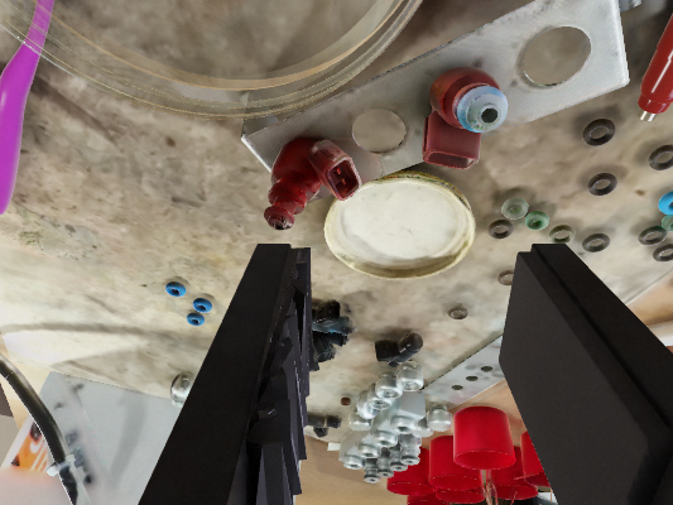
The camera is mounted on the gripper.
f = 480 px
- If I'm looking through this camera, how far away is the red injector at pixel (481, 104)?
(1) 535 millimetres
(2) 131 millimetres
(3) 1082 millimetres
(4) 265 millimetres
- 2
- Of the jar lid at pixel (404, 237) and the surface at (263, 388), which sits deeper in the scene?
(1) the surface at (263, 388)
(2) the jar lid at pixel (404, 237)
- 2
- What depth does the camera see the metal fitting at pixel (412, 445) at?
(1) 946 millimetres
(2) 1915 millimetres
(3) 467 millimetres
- 3
